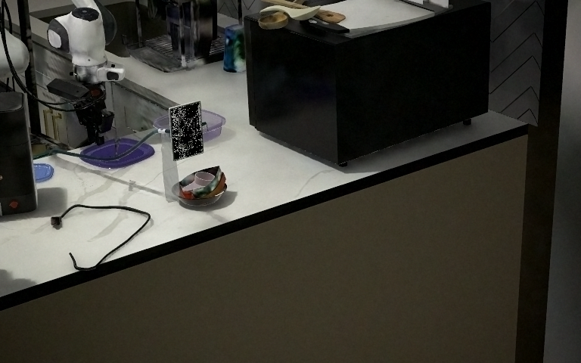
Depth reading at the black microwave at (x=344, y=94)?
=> 2.77 m
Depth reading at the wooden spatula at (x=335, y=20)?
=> 2.82 m
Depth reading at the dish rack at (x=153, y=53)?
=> 3.78 m
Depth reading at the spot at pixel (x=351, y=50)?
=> 2.75 m
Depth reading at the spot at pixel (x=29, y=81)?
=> 3.55 m
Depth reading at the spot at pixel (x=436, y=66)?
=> 2.94 m
